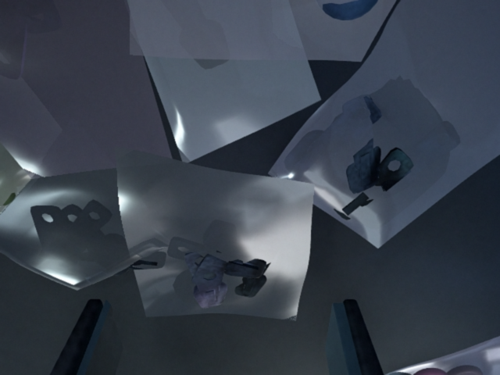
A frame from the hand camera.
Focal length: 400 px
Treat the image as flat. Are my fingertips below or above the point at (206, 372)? In the image, the fingertips are above the point at (206, 372).
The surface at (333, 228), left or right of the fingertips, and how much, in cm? For the surface at (333, 228): 3.3 centimetres to the right.
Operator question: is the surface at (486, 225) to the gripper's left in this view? No
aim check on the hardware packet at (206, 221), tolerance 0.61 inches No
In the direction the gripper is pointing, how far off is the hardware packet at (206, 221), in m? Close to 0.005 metres.
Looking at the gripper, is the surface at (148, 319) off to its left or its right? Left, judging by the image.
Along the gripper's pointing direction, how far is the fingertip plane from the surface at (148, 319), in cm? 1.4 centimetres.
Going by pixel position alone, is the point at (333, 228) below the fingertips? No.
